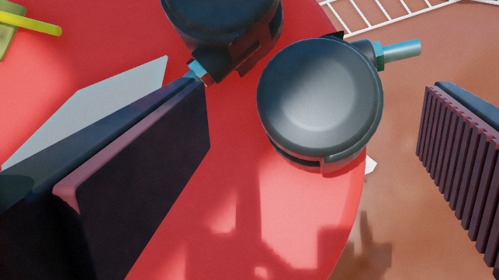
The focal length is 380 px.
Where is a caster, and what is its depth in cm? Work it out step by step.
Position in the image: (317, 81)
Endpoints: (274, 55), (381, 117)
Apparent size = √((381 − 274)² + (117 − 55)²) = 124 px
Actual size ≈ 5.0 cm
Distance from the camera = focal length × actual size / apparent size = 380 × 5.0 / 124 = 15.3 cm
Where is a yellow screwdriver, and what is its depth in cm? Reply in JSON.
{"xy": [5, 17], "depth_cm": 19.5}
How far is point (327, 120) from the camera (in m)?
0.148
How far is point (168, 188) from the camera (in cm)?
8.6
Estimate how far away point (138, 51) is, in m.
0.201
